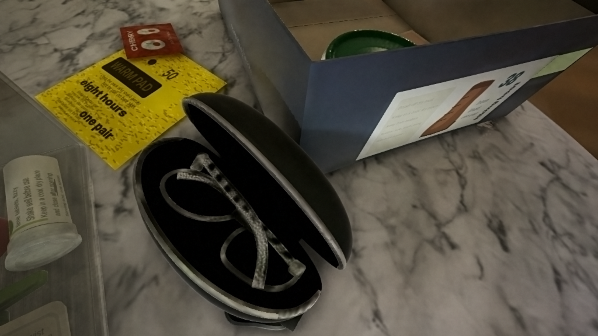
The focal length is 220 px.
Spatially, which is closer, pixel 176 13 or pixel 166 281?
pixel 166 281

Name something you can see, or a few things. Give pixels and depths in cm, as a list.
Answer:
- glasses [184, 195]: 15.9 cm
- red small packet [163, 41]: 26.6 cm
- yellow packet [116, 90]: 23.1 cm

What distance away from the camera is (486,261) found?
0.17 m

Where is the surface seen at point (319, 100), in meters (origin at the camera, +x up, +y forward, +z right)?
(0.035, 0.115, 0.010)

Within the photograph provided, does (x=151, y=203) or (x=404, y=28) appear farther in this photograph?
(x=404, y=28)

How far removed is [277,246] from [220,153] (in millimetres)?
94

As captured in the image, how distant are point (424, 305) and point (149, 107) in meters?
0.29

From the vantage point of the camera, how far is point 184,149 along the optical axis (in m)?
0.19

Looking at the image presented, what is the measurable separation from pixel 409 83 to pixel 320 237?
0.12 meters

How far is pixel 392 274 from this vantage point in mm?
166

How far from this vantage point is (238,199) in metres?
0.16

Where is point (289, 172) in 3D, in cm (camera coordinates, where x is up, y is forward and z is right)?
(-0.2, 10.9, -0.5)

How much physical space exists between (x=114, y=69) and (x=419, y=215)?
1.147ft

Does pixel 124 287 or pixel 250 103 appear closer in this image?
pixel 124 287

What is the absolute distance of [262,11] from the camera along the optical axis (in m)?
0.13

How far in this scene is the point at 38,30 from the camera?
279mm

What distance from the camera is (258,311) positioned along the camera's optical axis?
110 millimetres

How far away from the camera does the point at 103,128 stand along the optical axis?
0.688 ft
